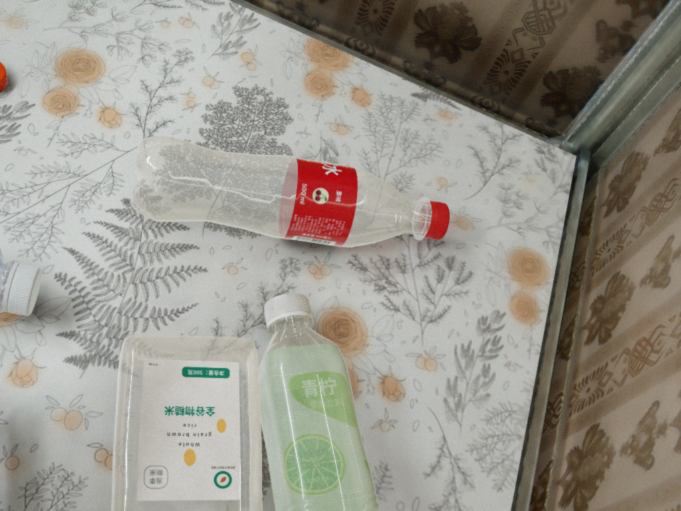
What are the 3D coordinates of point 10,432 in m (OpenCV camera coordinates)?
(-0.205, 0.110, 0.503)

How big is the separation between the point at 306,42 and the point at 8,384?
1.314 feet

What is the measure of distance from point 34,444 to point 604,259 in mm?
480

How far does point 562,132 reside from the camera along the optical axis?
83.1cm

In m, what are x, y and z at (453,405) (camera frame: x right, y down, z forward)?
(0.083, 0.110, 0.597)

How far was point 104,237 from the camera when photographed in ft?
1.928

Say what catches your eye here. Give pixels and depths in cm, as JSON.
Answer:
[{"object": "clear plastic bottle", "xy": [168, 185], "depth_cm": 56.0}]

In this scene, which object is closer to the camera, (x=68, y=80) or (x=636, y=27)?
(x=68, y=80)

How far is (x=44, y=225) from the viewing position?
580 mm

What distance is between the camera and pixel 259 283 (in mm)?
604

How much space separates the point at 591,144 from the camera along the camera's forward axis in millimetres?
788

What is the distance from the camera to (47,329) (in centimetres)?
54.2

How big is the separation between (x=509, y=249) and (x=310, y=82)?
8.94 inches

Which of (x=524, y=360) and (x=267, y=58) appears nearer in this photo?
(x=524, y=360)

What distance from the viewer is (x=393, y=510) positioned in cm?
54.5

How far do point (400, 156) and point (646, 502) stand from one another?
1.137 feet

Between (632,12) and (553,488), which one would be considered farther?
(632,12)

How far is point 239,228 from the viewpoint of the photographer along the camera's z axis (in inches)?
24.53
